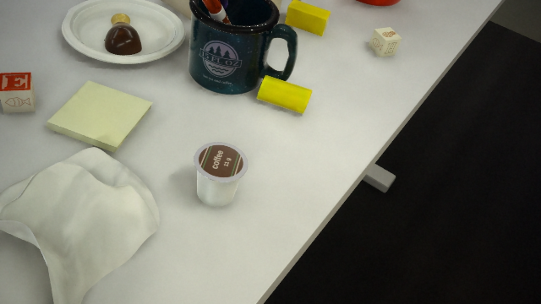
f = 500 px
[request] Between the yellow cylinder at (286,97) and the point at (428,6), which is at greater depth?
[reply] The point at (428,6).
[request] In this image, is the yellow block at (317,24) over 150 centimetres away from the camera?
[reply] No.
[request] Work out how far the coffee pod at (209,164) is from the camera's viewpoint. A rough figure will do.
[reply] 45 centimetres.
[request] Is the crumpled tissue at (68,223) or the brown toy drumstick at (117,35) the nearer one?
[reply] The crumpled tissue.
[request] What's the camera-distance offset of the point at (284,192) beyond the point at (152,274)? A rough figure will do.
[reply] 9 centimetres.
